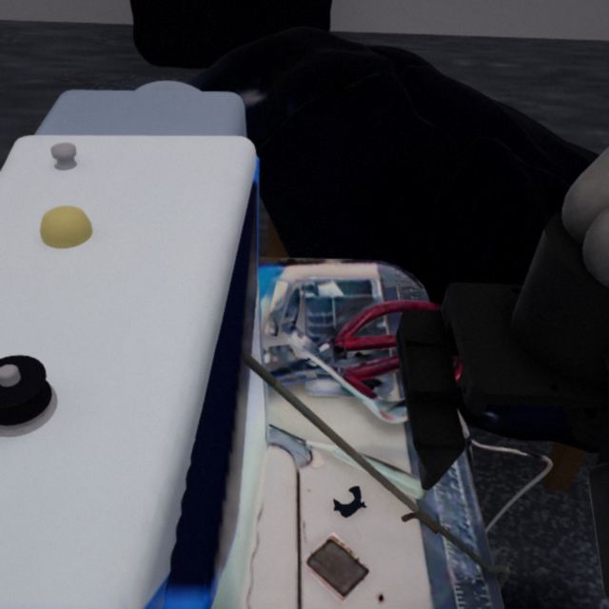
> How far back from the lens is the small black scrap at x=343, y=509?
In this image, the depth of the small black scrap at x=343, y=509 is roughly 0.455 m.
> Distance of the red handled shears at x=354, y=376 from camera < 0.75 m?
Yes
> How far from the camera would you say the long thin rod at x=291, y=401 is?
The z-distance from the camera to the long thin rod at x=291, y=401 is 0.300 m.
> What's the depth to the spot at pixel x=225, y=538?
The spot at pixel x=225, y=538 sits 0.220 m from the camera.
